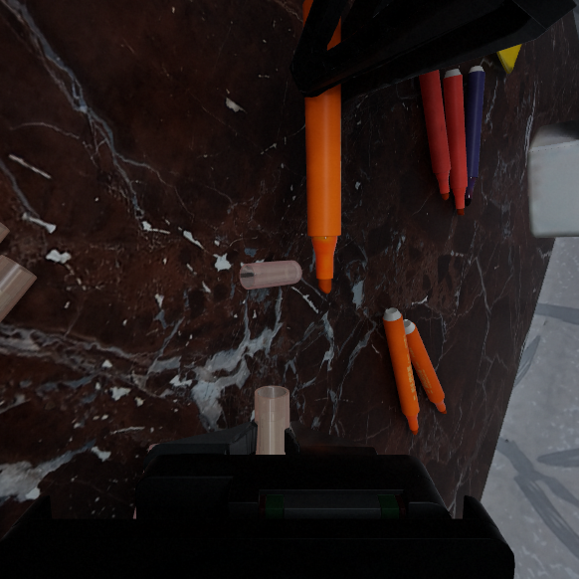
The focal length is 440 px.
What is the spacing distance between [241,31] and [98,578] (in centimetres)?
24.1

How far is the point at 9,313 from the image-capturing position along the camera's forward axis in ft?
0.557

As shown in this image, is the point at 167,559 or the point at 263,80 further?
the point at 263,80

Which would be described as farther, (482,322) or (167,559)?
(482,322)

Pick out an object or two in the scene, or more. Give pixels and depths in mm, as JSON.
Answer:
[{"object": "red pen", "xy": [459, 158], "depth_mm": 387}, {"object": "orange pen", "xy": [405, 372], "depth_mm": 355}, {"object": "translucent pen cap", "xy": [260, 274], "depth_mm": 238}]

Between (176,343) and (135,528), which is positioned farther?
(176,343)

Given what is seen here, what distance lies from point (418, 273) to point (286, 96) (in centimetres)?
19.5

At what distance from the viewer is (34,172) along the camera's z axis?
0.561ft

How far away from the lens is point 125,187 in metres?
0.197

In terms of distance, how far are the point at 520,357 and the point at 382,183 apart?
1.270ft

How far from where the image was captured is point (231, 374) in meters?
0.249

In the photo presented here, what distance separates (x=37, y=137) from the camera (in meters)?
0.171

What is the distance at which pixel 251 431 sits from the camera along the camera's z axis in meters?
0.161

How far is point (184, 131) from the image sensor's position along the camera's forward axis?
21.4 cm

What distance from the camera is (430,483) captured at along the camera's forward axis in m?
0.100

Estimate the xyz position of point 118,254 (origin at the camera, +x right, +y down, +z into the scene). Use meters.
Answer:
(-0.077, -0.016, 0.197)

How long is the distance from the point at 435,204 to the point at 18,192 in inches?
12.76

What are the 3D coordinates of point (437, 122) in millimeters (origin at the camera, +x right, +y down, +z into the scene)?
(119, -135, 355)
